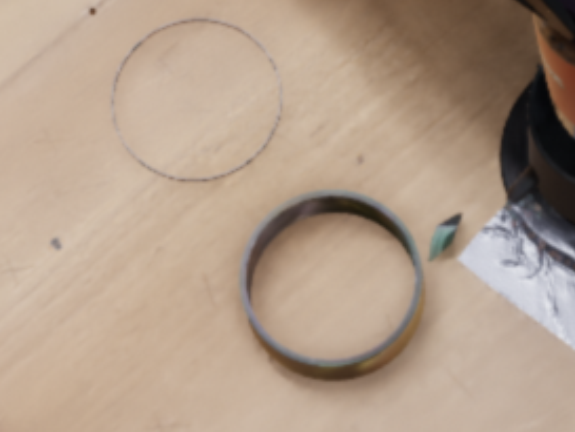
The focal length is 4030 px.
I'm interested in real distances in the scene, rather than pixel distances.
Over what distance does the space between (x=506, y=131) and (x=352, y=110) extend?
71 millimetres

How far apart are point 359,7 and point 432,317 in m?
0.153

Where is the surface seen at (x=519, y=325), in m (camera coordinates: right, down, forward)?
(0.104, 0.049, 1.808)

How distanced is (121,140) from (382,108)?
12.1 cm

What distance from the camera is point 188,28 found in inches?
73.39

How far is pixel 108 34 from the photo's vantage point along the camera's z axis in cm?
186.7

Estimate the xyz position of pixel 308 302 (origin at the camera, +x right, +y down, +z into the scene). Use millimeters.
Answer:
(10, 39, 1819)

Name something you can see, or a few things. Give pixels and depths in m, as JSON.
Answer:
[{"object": "ring", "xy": [285, 357], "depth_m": 1.790}]

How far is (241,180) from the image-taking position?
1.840m

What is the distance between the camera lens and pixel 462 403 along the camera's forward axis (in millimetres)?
1799

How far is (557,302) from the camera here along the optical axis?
1.810 meters

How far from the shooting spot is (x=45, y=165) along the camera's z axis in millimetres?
1850

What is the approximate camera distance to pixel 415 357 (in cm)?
180.8

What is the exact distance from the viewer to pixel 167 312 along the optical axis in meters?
1.824
